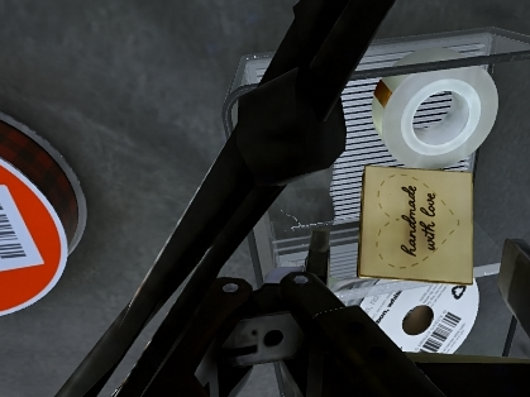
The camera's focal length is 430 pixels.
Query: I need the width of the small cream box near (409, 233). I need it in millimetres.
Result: My estimate is 51 mm.
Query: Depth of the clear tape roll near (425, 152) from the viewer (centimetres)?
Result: Approximately 19.8 cm.
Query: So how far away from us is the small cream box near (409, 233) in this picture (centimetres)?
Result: It's roughly 19.4 cm from the lens.
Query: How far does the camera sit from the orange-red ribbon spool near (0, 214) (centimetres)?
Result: Maybe 17.2 cm.
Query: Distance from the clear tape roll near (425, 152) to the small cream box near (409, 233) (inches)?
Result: I get 1.5 in.
